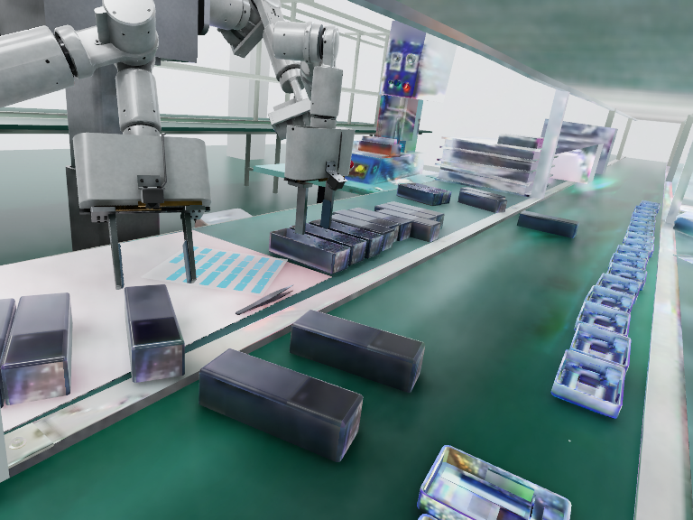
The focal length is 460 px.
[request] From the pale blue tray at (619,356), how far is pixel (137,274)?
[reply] It comes to 756 millimeters.
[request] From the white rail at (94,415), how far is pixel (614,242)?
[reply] It comes to 1453 millimeters.
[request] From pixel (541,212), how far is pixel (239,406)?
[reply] It comes to 1574 millimeters.
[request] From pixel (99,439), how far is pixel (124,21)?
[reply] It comes to 466 millimeters.
